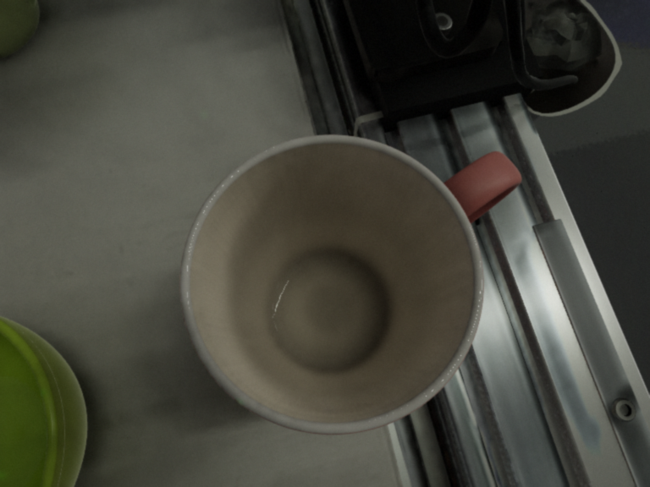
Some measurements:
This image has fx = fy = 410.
The pink mug at (302, 244) and the spot at (406, 299) sit about two inches from each other.
The camera's distance to the pink mug at (302, 244) comes out to eight inches.
From the lens, the spot at (182, 52) is about ten inches away.
The straight-line distance between the spot at (93, 160) and the spot at (182, 52) is three inches.
Between the spot at (93, 160) and the spot at (406, 299), the one more in the foreground is the spot at (406, 299).
